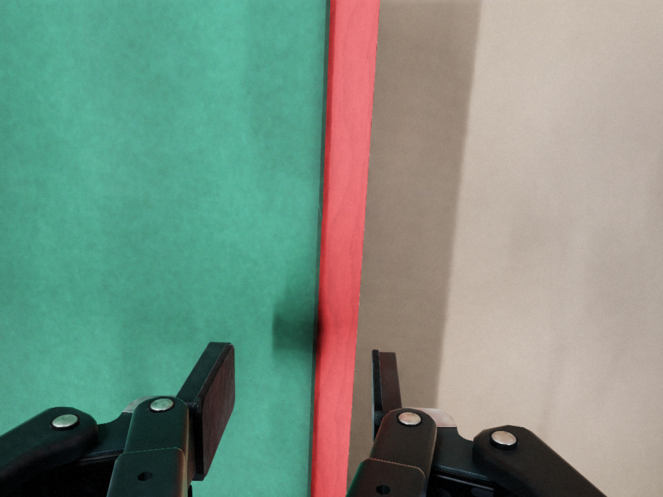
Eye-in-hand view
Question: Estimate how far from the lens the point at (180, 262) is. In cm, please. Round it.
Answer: Roughly 19 cm from the viewpoint.

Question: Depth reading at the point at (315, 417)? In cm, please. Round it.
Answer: The camera is 20 cm from the point at (315, 417).

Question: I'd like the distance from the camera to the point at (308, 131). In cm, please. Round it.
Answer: Looks like 17 cm.

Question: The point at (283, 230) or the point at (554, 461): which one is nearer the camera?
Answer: Going with the point at (554, 461).

